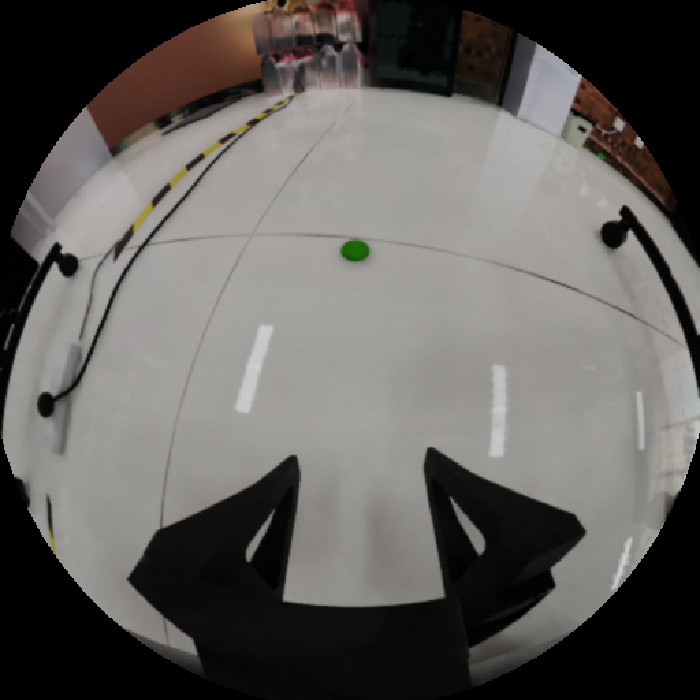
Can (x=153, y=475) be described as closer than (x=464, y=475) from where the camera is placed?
No

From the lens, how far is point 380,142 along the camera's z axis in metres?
0.376

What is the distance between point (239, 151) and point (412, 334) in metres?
0.585

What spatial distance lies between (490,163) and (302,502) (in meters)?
0.635

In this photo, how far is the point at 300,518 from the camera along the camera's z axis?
0.157m

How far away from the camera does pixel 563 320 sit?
0.212m

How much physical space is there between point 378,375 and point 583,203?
0.676m

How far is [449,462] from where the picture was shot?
0.271ft

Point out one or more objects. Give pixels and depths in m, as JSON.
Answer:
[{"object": "whiteboard stand", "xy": [606, 235], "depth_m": 0.262}, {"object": "white power strip", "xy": [70, 361], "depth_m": 0.200}, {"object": "small green disc", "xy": [354, 253], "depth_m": 0.239}]

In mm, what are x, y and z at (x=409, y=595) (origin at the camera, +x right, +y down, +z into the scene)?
(48, 198, 125)

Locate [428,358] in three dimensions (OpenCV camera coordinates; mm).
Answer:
(66, 8, 202)

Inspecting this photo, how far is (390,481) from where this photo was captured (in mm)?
166

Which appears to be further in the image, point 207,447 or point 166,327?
point 166,327

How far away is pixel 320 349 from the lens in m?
0.209

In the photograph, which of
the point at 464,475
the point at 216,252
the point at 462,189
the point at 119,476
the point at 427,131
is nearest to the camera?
the point at 464,475

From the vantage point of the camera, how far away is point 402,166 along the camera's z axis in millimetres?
330

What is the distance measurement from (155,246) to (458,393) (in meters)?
0.463

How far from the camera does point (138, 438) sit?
0.179 meters
